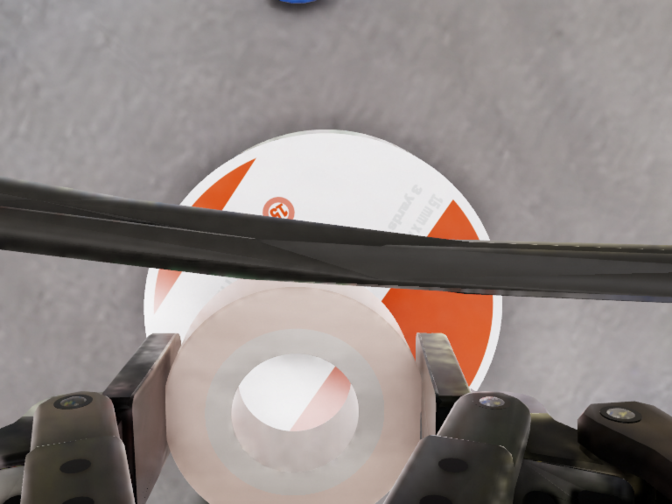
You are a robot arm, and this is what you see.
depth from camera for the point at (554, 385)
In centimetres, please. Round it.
24
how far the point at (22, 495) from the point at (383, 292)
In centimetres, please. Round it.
13
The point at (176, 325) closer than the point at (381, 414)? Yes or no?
No.
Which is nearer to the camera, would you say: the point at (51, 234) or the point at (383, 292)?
point at (51, 234)
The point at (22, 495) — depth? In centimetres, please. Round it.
8
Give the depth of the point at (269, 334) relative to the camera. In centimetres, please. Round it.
14
